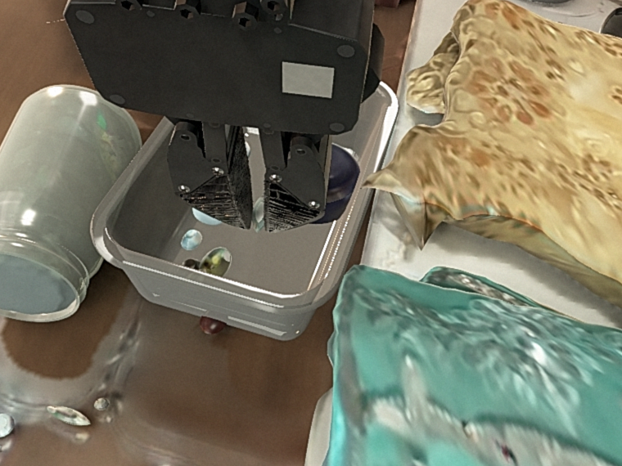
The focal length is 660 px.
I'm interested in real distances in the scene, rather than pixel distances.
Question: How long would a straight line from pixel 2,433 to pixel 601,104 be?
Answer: around 32.7 cm

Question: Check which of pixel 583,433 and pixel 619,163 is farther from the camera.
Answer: pixel 619,163

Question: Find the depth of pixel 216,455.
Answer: around 29.9 cm

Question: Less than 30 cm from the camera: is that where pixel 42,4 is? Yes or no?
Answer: no

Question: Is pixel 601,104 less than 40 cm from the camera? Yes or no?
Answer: yes

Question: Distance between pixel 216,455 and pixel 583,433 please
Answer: around 16.1 cm

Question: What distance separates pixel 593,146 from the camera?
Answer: around 31.6 cm

